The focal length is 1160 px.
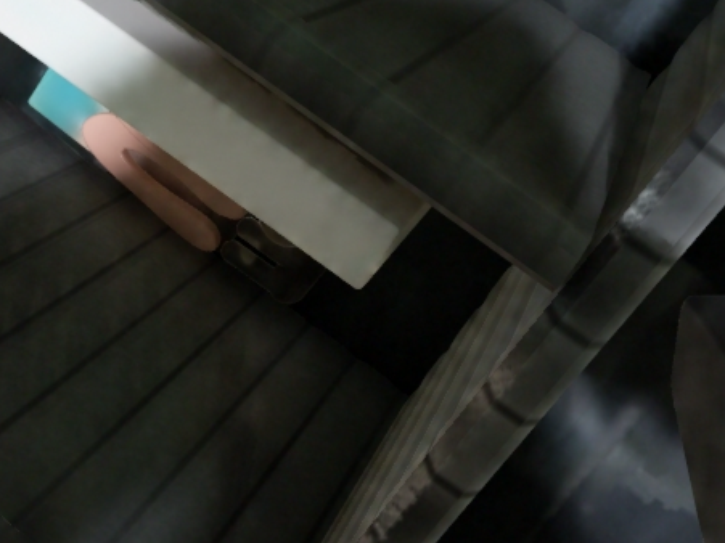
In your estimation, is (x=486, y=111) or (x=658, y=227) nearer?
(x=658, y=227)

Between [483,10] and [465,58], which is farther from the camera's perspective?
[483,10]

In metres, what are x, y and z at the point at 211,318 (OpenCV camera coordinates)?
(-0.038, 0.012, 0.295)

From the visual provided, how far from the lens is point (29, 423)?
0.232 metres

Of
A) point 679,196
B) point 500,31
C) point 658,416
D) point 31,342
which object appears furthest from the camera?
point 658,416

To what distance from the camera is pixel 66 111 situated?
31.5 cm

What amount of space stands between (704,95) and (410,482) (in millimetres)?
71

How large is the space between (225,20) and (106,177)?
0.172 meters

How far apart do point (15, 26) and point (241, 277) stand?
5.11 inches

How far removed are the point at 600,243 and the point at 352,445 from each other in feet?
0.469

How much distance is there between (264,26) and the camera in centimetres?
15.7

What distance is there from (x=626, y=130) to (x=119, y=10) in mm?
94

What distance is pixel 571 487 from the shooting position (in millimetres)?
314

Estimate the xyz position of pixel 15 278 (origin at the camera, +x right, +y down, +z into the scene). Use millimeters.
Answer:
(-79, 2, 265)

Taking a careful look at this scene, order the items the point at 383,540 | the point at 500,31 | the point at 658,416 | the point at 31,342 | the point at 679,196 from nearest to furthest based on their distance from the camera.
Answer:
the point at 679,196 < the point at 383,540 < the point at 500,31 < the point at 31,342 < the point at 658,416

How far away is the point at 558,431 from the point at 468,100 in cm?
15.1

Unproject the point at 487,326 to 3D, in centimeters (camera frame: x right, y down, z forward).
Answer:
(2.5, 1.1, 23.1)

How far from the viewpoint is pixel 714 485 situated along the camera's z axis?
0.308 feet

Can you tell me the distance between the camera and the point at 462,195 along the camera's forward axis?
0.155 m

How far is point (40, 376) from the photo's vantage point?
245mm

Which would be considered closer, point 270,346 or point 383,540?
point 383,540

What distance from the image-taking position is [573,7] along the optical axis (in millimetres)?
272

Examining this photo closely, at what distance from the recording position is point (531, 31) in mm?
238
